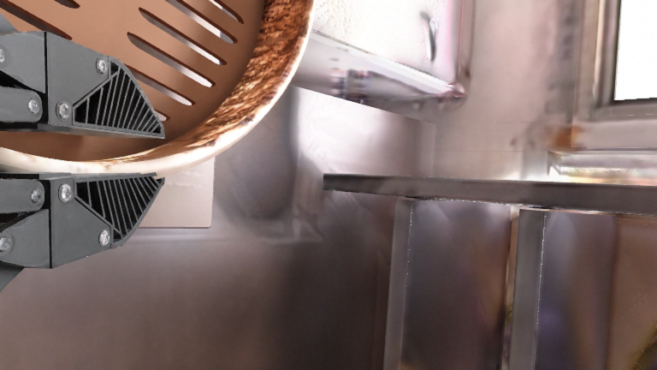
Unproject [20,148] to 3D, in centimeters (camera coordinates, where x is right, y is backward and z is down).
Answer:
(-11.7, -17.3, -1.4)

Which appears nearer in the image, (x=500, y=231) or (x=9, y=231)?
(x=9, y=231)

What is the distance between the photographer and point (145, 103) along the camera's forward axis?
17.2 centimetres

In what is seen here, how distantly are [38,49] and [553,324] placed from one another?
1.670ft

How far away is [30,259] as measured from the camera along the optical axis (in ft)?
0.373

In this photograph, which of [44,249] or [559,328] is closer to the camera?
[44,249]

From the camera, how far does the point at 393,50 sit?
2.074 ft

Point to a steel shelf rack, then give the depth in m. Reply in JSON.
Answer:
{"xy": [461, 243], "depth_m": 0.640}

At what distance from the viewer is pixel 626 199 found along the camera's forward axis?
39.2 centimetres

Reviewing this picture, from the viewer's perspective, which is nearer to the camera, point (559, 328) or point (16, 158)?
point (16, 158)

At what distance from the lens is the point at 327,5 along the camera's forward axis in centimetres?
53.8

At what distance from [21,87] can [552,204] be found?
43.4 centimetres

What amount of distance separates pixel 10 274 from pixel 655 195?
17.27 inches

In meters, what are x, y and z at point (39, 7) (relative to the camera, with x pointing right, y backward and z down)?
(-0.111, -0.176, -0.068)

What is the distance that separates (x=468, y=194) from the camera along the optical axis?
0.494m

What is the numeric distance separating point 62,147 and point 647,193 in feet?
1.390

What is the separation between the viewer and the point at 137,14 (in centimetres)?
20.2

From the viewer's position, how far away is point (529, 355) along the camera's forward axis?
44.6 cm
